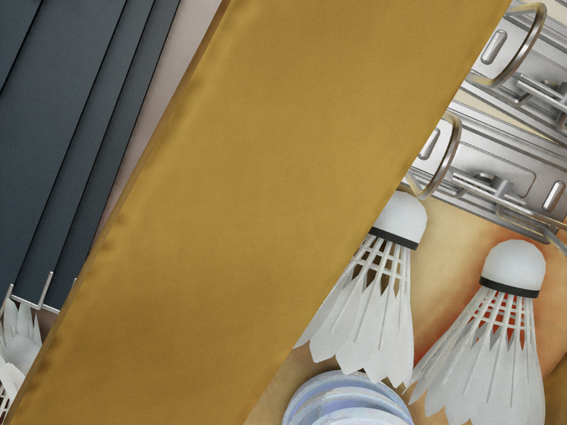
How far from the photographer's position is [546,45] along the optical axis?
0.288 m

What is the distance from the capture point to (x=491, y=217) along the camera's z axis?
0.308m

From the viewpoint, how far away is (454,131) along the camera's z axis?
24.6cm

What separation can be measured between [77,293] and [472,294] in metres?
0.228

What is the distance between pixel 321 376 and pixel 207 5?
18.3cm

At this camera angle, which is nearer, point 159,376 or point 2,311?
point 159,376

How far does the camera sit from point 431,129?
6.58 inches

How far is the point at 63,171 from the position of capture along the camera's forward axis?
31.3cm

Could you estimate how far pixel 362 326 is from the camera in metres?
0.279

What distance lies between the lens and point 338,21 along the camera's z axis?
135mm

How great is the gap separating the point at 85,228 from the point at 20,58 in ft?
0.272

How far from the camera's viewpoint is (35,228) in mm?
318

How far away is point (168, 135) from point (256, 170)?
2.3cm

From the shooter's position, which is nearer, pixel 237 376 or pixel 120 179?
pixel 237 376

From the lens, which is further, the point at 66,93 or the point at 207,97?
the point at 66,93

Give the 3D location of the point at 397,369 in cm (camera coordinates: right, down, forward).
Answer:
(4.8, 6.6, 28.4)

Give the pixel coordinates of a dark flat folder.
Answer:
(71, 267)

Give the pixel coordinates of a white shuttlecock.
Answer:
(508, 396)

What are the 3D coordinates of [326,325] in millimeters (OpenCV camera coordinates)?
(18, 47, 281)
